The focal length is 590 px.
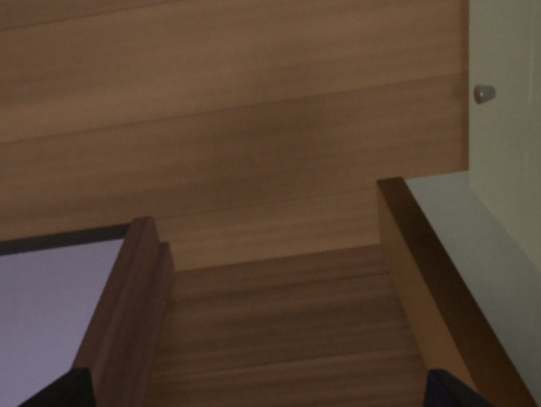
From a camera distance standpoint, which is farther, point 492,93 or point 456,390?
point 492,93

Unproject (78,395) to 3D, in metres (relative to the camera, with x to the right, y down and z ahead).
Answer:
(-0.034, 0.034, 0.102)

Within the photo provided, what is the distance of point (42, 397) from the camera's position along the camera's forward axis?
0.305 ft

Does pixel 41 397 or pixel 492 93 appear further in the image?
pixel 492 93

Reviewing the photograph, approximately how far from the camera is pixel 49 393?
0.312 feet

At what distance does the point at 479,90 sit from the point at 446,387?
665 mm

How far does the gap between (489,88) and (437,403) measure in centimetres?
66.9

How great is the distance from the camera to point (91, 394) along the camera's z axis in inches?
4.34

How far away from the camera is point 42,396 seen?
9.4cm

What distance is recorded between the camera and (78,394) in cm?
10.2

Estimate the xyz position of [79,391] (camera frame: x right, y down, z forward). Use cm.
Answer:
(-3.4, 3.3, 10.3)

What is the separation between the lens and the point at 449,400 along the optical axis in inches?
3.82

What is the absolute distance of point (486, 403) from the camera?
9.2cm

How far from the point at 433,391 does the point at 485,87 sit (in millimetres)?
664

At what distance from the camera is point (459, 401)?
93 millimetres

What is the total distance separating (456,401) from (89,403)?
0.214ft

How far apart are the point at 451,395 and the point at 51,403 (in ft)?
0.209

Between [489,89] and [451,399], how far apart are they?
0.674 meters

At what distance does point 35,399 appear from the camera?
0.304 ft

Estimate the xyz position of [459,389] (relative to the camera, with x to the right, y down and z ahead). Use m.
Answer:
(0.031, 0.031, 0.098)
